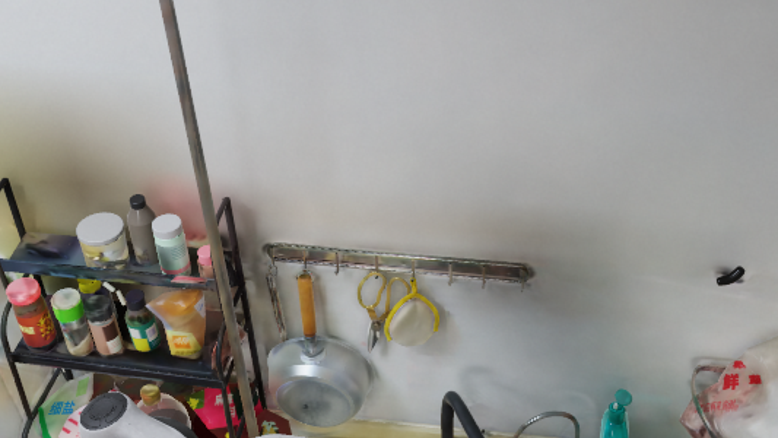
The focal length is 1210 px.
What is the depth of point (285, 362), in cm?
223.5
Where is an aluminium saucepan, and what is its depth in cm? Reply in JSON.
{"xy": [321, 370], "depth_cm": 221.5}
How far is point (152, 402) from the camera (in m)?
2.14
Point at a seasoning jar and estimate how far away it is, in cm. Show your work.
Location: (110, 329)
Endpoints: (94, 296), (113, 354)
Size in pixels = √((113 - 94)² + (354 - 296)²) = 61 px
True size ≈ 11.3 cm
Depth = focal length · true size / size in pixels = 1210 · 11.3 / 61 = 224.1 cm
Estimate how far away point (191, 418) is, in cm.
234.9
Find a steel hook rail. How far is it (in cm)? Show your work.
Location: (342, 259)
Endpoints: (268, 255), (528, 278)
Size in pixels = √((528 - 268)² + (278 - 255)²) = 261 px
True size ≈ 45.9 cm
Depth = focal length · true size / size in pixels = 1210 · 45.9 / 261 = 212.8 cm
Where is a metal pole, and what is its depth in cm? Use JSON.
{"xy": [196, 156], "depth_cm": 181.1}
